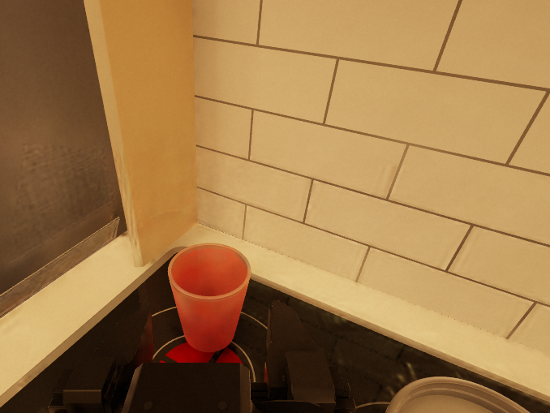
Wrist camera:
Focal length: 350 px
How much deeper does the point at (x=450, y=398) sit in the image than the point at (x=147, y=382) (cm)? A rough figure will do. Number only. -> 7
Depth reading at the red cup located at (x=204, y=315) (cm)? A rough figure will do. Number only. -> 17
What distance separates the red cup located at (x=204, y=315) from the point at (x=205, y=70) (cm)? A rough figure will do. Number only. -> 16
